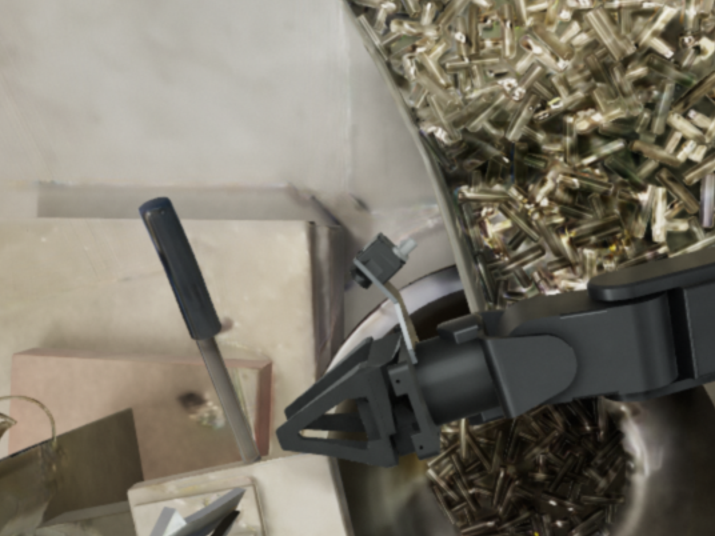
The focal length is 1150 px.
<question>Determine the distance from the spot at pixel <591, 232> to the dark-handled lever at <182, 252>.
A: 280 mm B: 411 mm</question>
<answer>B: 411 mm</answer>
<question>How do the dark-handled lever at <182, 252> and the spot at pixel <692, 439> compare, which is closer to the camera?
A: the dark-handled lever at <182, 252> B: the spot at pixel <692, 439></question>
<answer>A: the dark-handled lever at <182, 252></answer>
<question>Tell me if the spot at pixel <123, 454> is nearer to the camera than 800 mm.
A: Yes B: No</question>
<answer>B: No</answer>
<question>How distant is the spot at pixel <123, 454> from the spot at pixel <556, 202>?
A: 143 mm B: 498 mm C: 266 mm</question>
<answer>B: 498 mm</answer>
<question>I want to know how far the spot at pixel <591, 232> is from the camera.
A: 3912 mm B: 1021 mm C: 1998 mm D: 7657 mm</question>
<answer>B: 1021 mm</answer>
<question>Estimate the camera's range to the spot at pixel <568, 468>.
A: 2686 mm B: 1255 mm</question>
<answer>B: 1255 mm</answer>
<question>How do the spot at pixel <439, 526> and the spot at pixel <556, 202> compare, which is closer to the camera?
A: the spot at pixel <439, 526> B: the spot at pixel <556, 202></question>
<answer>B: the spot at pixel <556, 202></answer>
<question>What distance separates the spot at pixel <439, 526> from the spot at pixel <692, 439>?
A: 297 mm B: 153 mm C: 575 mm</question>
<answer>A: 297 mm</answer>
